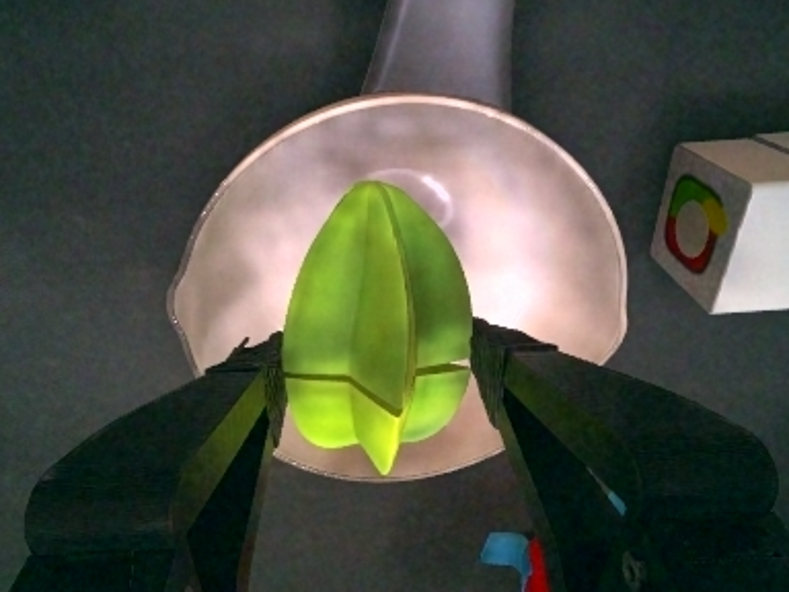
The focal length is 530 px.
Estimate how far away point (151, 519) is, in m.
0.070
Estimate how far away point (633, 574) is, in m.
0.073
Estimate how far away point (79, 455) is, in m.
0.078
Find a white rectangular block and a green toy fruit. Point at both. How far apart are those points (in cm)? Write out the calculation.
White rectangular block: pixel (740, 225), depth ≈ 12.7 cm
Green toy fruit: pixel (405, 305), depth ≈ 11.5 cm
Gap in the image plane ≈ 8.3 cm
Depth gap = 12.7 - 11.5 = 1.2 cm
Total distance = sqrt(gap in the image plane^2 + depth gap^2) = sqrt(8.3^2 + 1.2^2) = 8.4 cm
